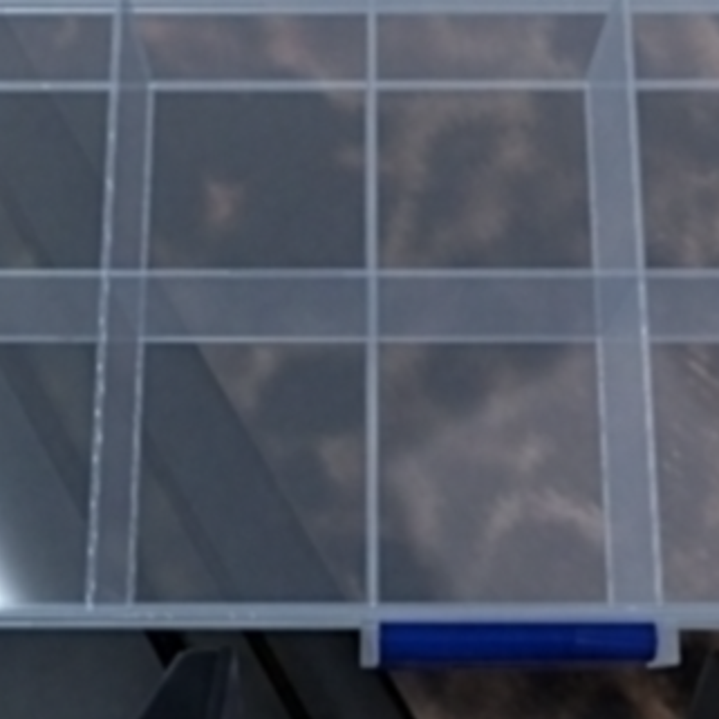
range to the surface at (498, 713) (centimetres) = 12.5
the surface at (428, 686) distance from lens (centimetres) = 12.5
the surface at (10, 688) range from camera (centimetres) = 12.5
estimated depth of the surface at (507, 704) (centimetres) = 12.5
